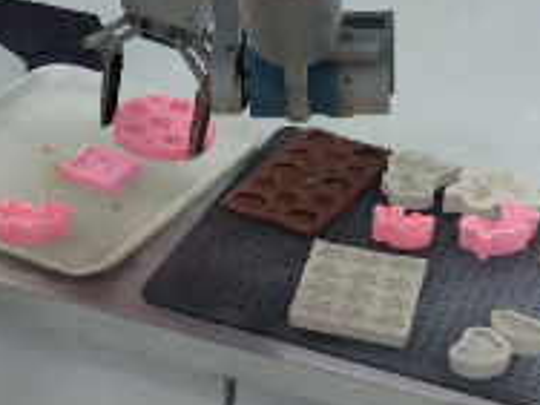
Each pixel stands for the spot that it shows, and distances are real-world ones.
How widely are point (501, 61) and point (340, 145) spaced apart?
0.339 m

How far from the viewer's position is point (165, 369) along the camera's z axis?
1644 mm

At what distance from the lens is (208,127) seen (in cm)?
173.2

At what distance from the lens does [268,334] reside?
61.31 inches

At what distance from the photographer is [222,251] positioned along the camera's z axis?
1.674 m

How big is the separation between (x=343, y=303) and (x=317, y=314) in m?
0.033

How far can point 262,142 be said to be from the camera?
188.6cm

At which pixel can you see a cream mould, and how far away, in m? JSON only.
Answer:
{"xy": [475, 199], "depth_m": 1.780}

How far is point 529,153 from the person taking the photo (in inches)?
75.78

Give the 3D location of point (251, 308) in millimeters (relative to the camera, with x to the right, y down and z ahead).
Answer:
(-17, 96, 1591)

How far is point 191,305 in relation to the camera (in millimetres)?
1585

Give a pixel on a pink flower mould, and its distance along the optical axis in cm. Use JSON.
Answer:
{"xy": [159, 136], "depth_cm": 169.8}

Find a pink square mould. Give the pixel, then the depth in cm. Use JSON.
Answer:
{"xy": [113, 170], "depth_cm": 177.0}

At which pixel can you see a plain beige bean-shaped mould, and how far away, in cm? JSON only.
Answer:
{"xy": [515, 326], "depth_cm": 159.4}

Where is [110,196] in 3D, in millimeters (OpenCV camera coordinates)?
(-157, -6, 1744)

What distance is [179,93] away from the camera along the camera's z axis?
77.49 inches
